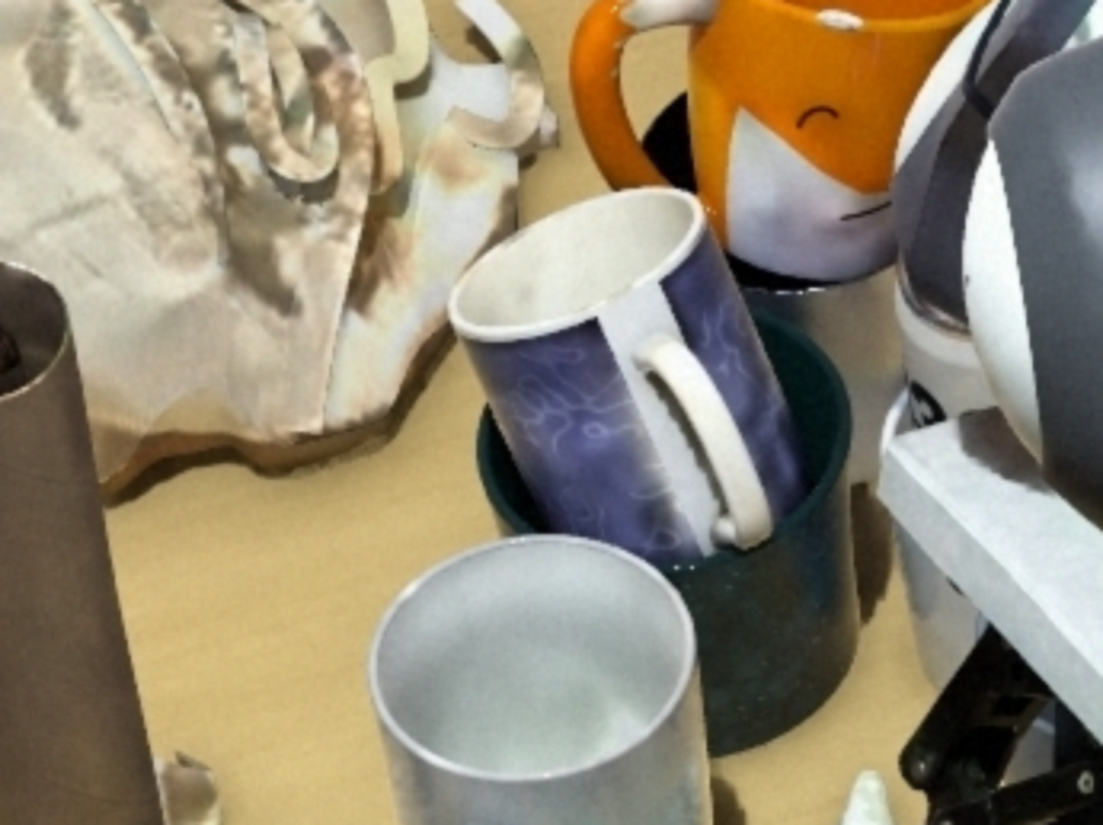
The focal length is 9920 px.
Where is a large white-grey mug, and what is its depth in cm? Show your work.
Location: (564, 708)
Opposite edges: (393, 806), (709, 771)
Size in the image = sqrt((709 - 393)^2 + (806 - 771)^2) = 318 px
Actual size ≈ 8.7 cm
Depth = focal length * actual size / size in the image = 9920 * 8.7 / 318 = 271.4 cm
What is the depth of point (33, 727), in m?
2.627
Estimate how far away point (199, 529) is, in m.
2.891
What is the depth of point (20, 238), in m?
2.847
